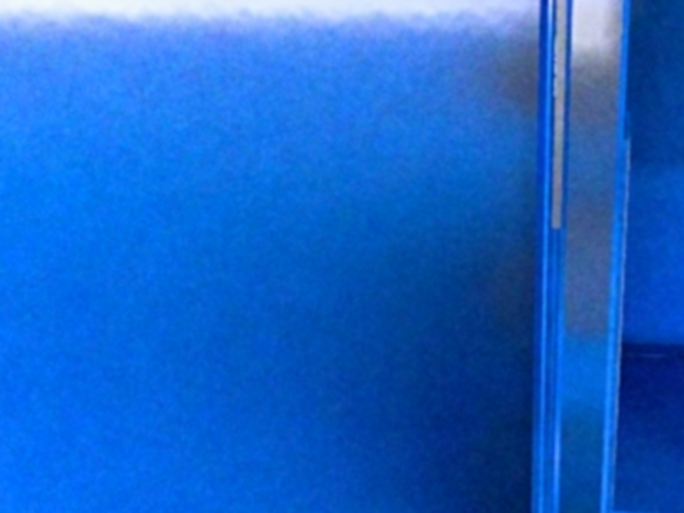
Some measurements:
Prompt: Work out which of pixel (601, 62) and pixel (536, 89) is closer to the camera.
Options: pixel (536, 89) | pixel (601, 62)
Response: pixel (601, 62)

Prompt: Measure how far pixel (536, 89) and pixel (308, 207) are from each other.
Options: 8 cm | 74 cm | 17 cm | 35 cm
Response: 8 cm

Prompt: Please report the distance between the lens and pixel (569, 229).
Options: 107 cm | 39 cm | 24 cm | 65 cm
Response: 24 cm

